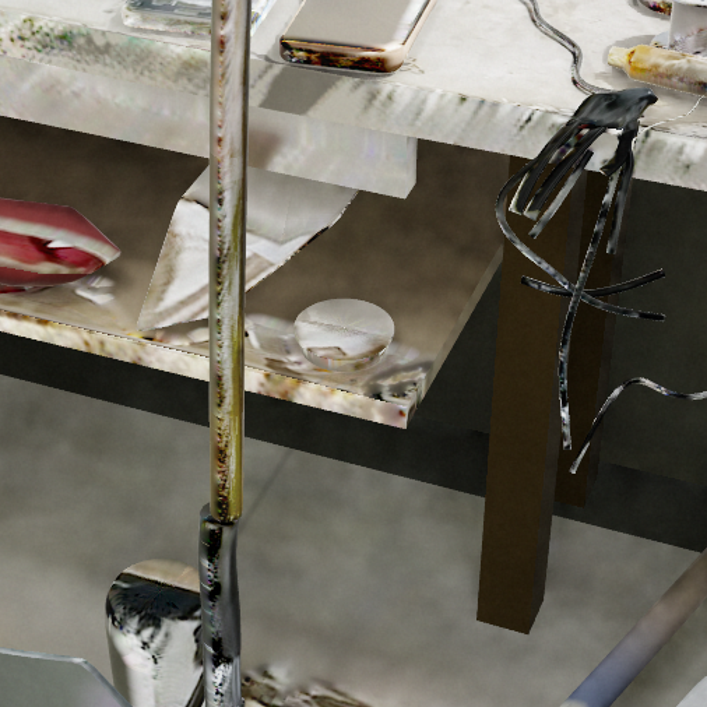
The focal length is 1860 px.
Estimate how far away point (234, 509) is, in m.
1.105
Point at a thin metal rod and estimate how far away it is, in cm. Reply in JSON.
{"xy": [217, 541], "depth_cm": 111.5}
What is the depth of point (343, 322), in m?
1.153
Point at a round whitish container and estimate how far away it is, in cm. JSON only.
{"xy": [341, 320], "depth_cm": 115.5}
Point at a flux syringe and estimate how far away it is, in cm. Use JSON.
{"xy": [689, 66], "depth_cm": 97.8}
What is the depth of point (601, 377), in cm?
149.1
